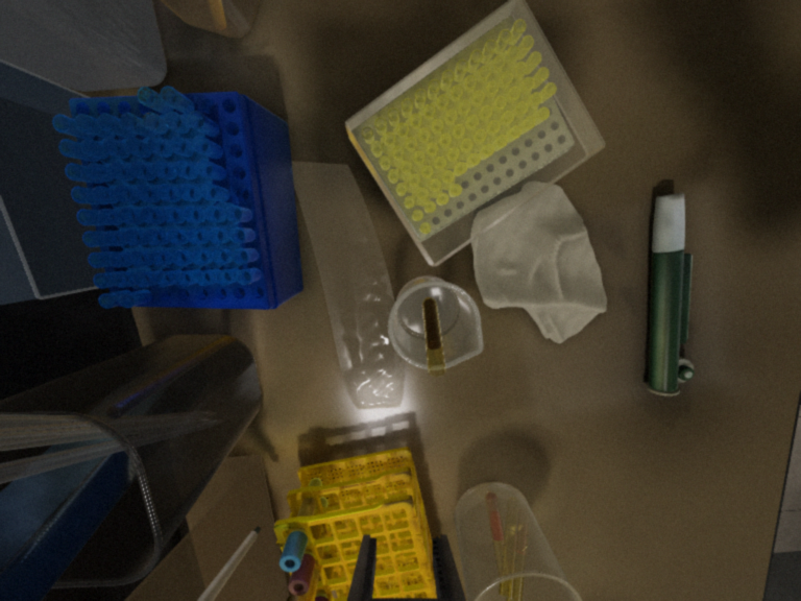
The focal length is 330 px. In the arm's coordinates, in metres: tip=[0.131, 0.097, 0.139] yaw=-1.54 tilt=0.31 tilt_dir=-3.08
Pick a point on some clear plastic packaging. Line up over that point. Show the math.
Clear plastic packaging: pixel (338, 236)
Going straight down, the gripper lands at: (401, 401)
Gap right in the picture ≈ -0.051 m
Gap up in the picture ≈ 0.149 m
Picture right, in the arm's axes = (cos(yaw), sin(yaw)) = (cos(-1.54), sin(-1.54)) = (0.031, -1.000)
Picture up, in the arm's axes = (-sin(yaw), cos(yaw)) = (1.000, 0.031)
Move = gap right × picture right + gap up × picture up = -0.051 × (0.031, -1.000) + 0.149 × (1.000, 0.031) = (0.147, 0.056) m
New position = tip + move = (0.131, 0.097) + (0.147, 0.056) = (0.278, 0.153) m
Length of the move = √(0.147² + 0.056²) = 0.157 m
Lined up before the move (within 0.02 m)? 0.157 ≥ 0.02, so no
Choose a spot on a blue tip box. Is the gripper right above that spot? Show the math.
Blue tip box: pixel (227, 191)
Going straight down, the gripper lands at: (401, 401)
Gap right in the picture ≈ -0.106 m
Gap up in the picture ≈ 0.176 m
Picture right, in the arm's axes = (cos(yaw), sin(yaw)) = (cos(-1.54), sin(-1.54)) = (0.031, -1.000)
Picture up, in the arm's axes = (-sin(yaw), cos(yaw)) = (1.000, 0.031)
Move = gap right × picture right + gap up × picture up = -0.106 × (0.031, -1.000) + 0.176 × (1.000, 0.031) = (0.173, 0.111) m
New position = tip + move = (0.131, 0.097) + (0.173, 0.111) = (0.304, 0.208) m
Length of the move = √(0.173² + 0.111²) = 0.206 m
Lined up (within 0.02 m)? 0.206 ≥ 0.02, so no
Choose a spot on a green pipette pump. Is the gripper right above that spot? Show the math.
Green pipette pump: pixel (669, 334)
Going straight down, the gripper lands at: (401, 401)
Gap right in the picture ≈ 0.216 m
Gap up in the picture ≈ 0.071 m
Picture right, in the arm's axes = (cos(yaw), sin(yaw)) = (cos(-1.54), sin(-1.54)) = (0.031, -1.000)
Picture up, in the arm's axes = (-sin(yaw), cos(yaw)) = (1.000, 0.031)
Move = gap right × picture right + gap up × picture up = 0.216 × (0.031, -1.000) + 0.071 × (1.000, 0.031) = (0.078, -0.214) m
New position = tip + move = (0.131, 0.097) + (0.078, -0.214) = (0.209, -0.117) m
Length of the move = √(0.078² + (-0.214)²) = 0.228 m
Lined up (within 0.02 m)? 0.228 ≥ 0.02, so no
